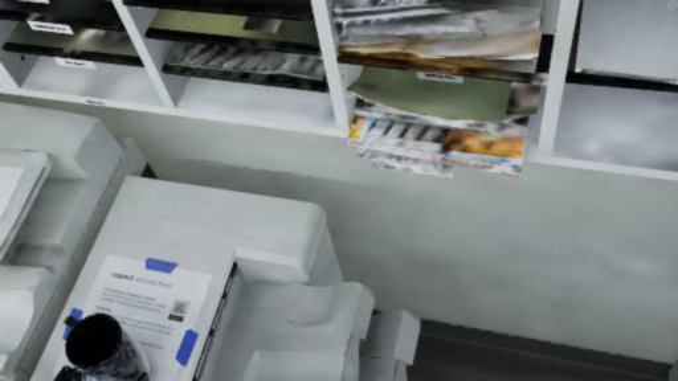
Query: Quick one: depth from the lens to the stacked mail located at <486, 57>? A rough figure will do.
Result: 0.7m
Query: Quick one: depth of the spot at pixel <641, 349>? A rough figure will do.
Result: 2.0m
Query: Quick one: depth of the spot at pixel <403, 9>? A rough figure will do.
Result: 0.8m
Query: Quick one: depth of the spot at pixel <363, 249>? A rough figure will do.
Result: 1.9m
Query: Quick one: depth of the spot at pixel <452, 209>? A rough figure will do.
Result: 1.6m
